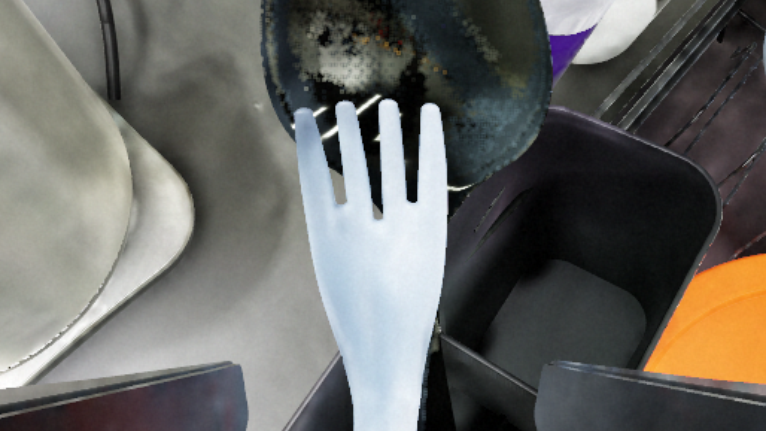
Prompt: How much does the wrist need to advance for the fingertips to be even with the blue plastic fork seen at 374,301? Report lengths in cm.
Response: 4.0cm

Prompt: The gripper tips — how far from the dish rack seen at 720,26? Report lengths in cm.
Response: 30.2cm

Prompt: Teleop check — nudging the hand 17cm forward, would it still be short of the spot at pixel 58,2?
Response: yes

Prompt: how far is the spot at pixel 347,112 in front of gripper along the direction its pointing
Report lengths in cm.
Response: 3.5cm

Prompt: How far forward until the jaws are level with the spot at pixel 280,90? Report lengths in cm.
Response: 5.7cm

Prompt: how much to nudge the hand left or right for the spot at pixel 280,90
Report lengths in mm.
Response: left by 22mm

